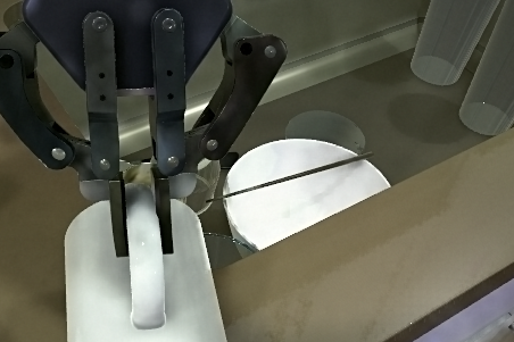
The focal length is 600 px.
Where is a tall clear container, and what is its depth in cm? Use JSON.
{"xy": [453, 19], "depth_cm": 82.2}
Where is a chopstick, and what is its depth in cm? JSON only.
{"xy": [272, 183], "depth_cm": 61.1}
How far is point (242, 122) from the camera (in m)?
0.258
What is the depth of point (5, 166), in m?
0.450
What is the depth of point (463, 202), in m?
0.446
